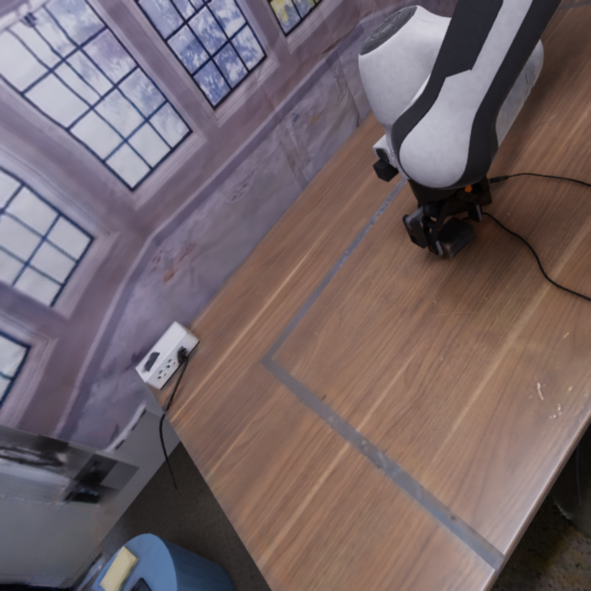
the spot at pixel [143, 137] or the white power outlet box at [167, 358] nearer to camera Pretty sure it's the spot at pixel [143, 137].
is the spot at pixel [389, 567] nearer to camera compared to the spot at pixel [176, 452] Yep.
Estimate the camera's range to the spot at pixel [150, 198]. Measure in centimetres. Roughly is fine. The spot at pixel [150, 198] sits about 76 centimetres away.
